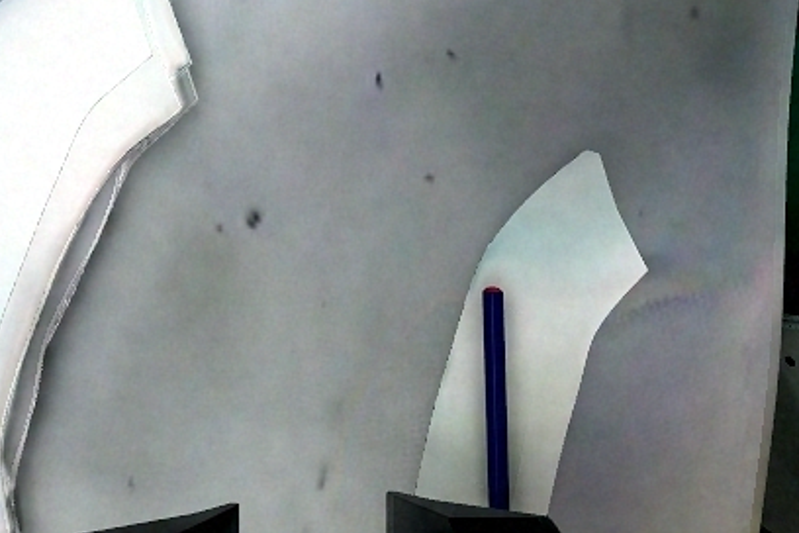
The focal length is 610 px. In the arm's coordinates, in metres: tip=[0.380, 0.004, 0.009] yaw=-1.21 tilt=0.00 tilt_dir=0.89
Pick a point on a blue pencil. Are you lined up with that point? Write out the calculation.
Blue pencil: pixel (498, 347)
Going straight down, the gripper lands at: (313, 443)
Error right in the picture ≈ 0.068 m
Error up in the picture ≈ 0.038 m
Picture right, in the arm's axes = (cos(yaw), sin(yaw)) = (cos(-1.21), sin(-1.21)) = (0.353, -0.936)
Picture up, in the arm's axes = (-sin(yaw), cos(yaw)) = (0.936, 0.353)
Move = error right × picture right + error up × picture up = 0.068 × (0.353, -0.936) + 0.038 × (0.936, 0.353) = (0.060, -0.050) m
Target = tip + move = (0.380, 0.004) + (0.060, -0.050) = (0.440, -0.046) m
Length of the move = √(0.060² + (-0.050)²) = 0.078 m
Lined up (within 0.02 m)? 0.078 ≥ 0.02, so no
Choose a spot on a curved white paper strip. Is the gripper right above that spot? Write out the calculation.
Curved white paper strip: pixel (543, 243)
Going straight down, the gripper lands at: (313, 443)
Error right in the picture ≈ 0.087 m
Error up in the picture ≈ 0.075 m
Picture right, in the arm's axes = (cos(yaw), sin(yaw)) = (cos(-1.21), sin(-1.21)) = (0.353, -0.936)
Picture up, in the arm's axes = (-sin(yaw), cos(yaw)) = (0.936, 0.353)
Move = error right × picture right + error up × picture up = 0.087 × (0.353, -0.936) + 0.075 × (0.936, 0.353) = (0.101, -0.055) m
Target = tip + move = (0.380, 0.004) + (0.101, -0.055) = (0.481, -0.051) m
Length of the move = √(0.101² + (-0.055)²) = 0.115 m
Lined up (within 0.02 m)? 0.115 ≥ 0.02, so no
